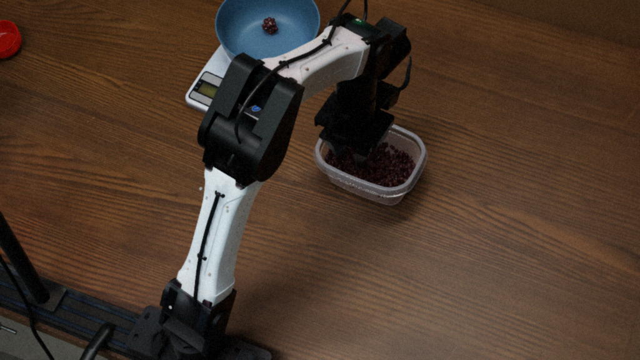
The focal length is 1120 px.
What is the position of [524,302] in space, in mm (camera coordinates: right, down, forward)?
(296, 178, 1614)

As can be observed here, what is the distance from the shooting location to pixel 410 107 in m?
1.803

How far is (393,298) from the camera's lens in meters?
1.625

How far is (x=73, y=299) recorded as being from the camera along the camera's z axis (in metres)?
1.625

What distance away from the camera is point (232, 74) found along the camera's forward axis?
1.306 meters

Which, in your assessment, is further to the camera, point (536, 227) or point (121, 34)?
point (121, 34)

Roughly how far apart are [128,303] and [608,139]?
0.784 metres

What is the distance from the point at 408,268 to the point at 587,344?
0.278 metres

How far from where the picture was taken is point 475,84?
182.4cm

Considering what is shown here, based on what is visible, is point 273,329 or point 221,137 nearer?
point 221,137

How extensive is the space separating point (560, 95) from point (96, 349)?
0.832 metres

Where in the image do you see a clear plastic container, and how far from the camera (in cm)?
[397, 135], 169.9 cm

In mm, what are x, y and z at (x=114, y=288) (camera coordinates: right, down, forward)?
(-305, 160, 1650)

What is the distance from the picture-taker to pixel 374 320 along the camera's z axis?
1.608 metres

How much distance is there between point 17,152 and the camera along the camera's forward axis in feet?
5.855

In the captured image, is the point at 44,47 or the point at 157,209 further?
the point at 44,47

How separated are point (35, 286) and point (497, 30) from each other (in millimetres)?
864

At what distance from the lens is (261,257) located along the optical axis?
1.668m
